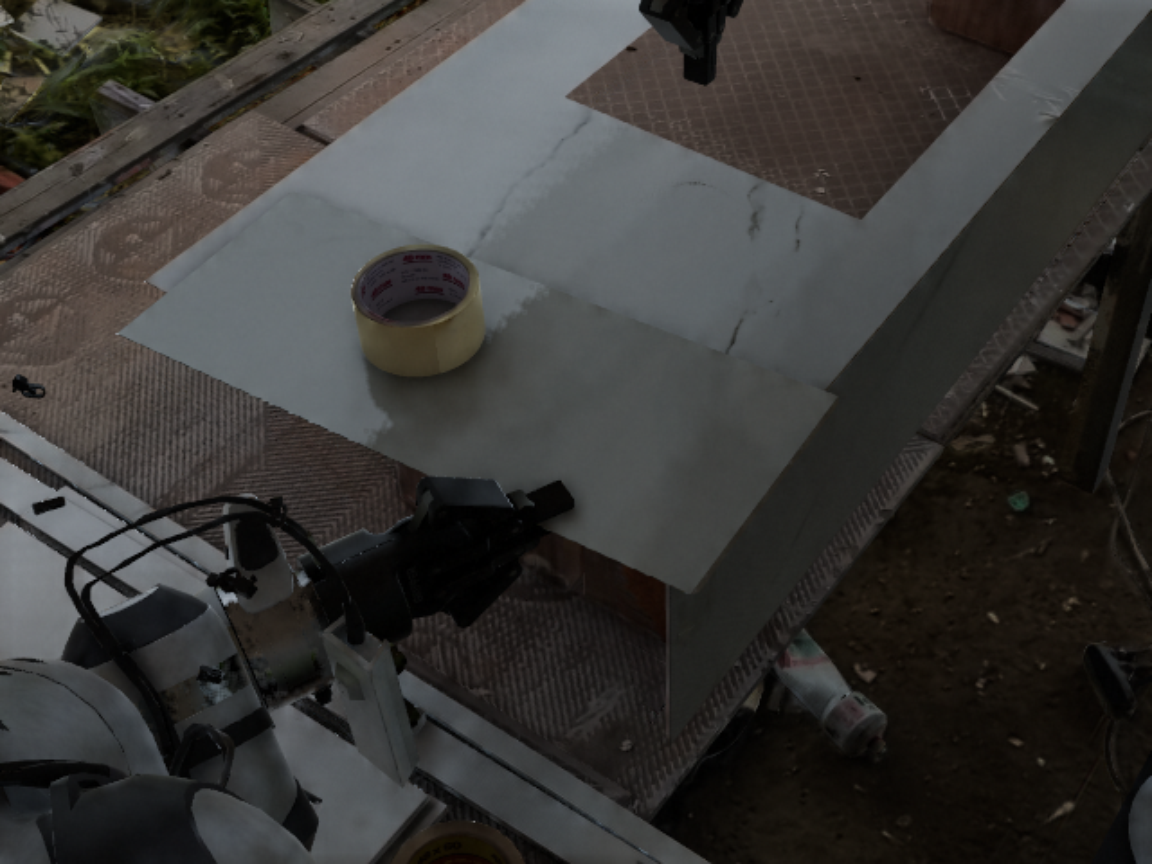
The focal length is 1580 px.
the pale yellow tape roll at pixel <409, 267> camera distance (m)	1.15
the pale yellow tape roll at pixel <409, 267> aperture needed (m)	0.09
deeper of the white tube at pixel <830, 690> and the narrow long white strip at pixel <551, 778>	white tube
